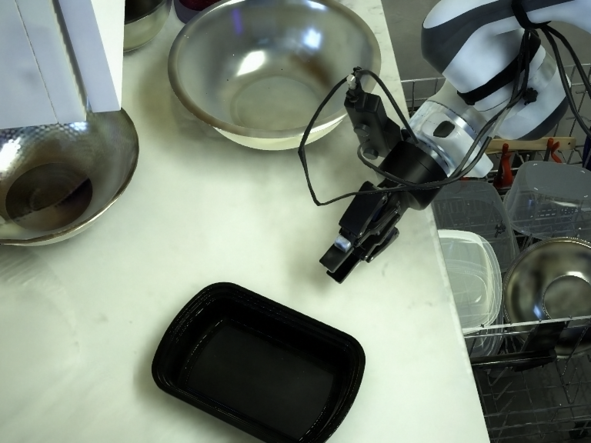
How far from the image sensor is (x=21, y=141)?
3.929ft

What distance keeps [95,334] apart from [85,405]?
0.090 m

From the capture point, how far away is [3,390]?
100.5cm

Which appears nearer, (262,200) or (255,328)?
(255,328)

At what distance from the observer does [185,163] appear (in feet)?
3.934

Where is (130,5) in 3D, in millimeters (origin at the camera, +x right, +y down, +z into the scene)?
(-259, -339, 1385)

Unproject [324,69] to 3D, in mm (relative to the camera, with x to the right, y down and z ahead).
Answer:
(42, -220, 1279)

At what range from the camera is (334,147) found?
1210mm

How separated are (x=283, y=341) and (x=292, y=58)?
46.4 cm

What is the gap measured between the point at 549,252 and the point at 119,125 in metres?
0.709

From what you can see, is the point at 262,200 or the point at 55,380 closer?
the point at 55,380

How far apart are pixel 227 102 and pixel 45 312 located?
0.398 m

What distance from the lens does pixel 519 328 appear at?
4.707ft

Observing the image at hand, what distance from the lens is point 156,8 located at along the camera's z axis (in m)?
1.247

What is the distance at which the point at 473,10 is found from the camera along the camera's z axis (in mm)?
883

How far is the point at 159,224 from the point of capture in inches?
44.85

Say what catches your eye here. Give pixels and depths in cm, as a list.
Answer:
- white flat panel [86,27]: 55.3 cm
- black plastic takeaway container [317,364]: 101.5 cm

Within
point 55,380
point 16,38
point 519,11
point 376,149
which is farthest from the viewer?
point 376,149
